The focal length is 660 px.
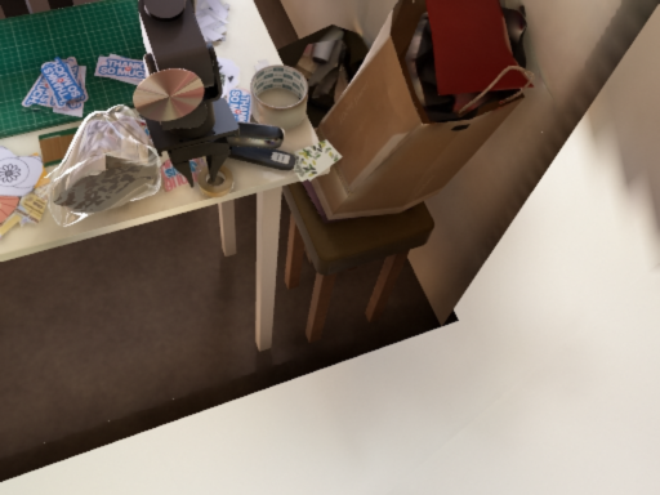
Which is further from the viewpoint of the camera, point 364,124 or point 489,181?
point 489,181

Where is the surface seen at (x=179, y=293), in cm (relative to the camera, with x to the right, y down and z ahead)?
(-37.1, 11.3, 162.8)

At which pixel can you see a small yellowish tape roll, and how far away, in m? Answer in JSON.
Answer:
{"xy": [210, 190], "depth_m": 0.871}

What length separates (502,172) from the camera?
1.189 m

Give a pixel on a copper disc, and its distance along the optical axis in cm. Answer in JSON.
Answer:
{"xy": [178, 85], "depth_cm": 66.4}

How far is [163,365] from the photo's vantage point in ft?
5.046

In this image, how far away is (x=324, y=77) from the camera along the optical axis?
1.560 metres

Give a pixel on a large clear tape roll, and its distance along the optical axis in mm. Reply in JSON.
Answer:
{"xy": [293, 114], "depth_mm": 924}

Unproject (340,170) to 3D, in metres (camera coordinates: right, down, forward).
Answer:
(0.019, -0.131, 1.122)

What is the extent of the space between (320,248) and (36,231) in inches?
20.36

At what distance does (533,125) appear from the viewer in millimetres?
1063

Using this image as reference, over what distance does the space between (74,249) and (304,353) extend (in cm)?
63.8

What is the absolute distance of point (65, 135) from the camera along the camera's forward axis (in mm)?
902

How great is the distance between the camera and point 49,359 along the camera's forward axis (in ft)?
4.982

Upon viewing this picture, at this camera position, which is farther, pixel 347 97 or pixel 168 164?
pixel 347 97

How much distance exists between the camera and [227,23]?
103.6 centimetres

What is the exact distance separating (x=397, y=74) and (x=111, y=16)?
0.451m

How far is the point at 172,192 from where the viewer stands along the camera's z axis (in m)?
0.879

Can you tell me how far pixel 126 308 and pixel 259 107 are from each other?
85.6 centimetres

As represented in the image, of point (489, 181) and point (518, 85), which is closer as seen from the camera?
point (518, 85)
